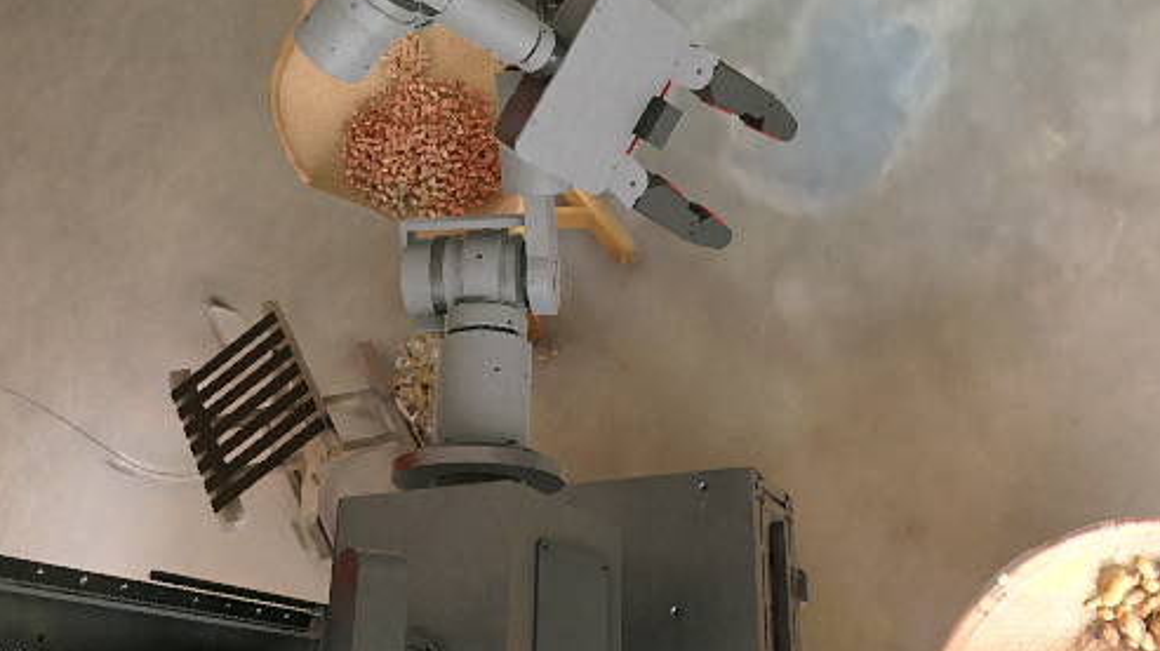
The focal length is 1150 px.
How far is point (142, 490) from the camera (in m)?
2.245
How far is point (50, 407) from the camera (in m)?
2.424
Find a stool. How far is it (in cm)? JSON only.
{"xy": [321, 428], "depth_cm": 176.0}
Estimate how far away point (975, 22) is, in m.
1.905
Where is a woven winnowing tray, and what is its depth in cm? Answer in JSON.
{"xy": [314, 109], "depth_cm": 191.2}
